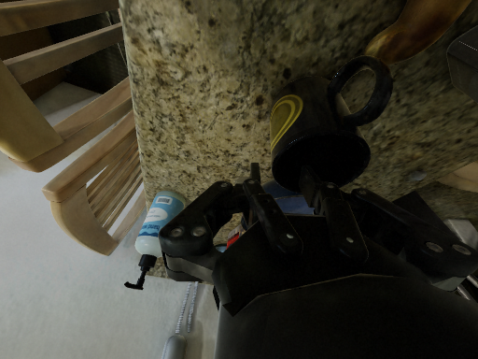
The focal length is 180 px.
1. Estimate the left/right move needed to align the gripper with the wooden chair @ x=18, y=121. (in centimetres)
Left by 31.6 cm.
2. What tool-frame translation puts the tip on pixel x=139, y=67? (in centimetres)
Left by 15.3 cm, up by 9.0 cm, forward by 7.6 cm.
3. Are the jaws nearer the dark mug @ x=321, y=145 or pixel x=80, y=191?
The dark mug.
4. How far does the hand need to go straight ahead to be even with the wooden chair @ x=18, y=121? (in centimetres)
6.2 cm.
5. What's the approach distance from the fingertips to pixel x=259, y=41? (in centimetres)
6.3 cm.
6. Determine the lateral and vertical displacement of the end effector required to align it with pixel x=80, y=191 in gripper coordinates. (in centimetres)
Left by 37.0 cm, down by 12.0 cm.
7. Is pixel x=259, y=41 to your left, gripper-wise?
Yes.
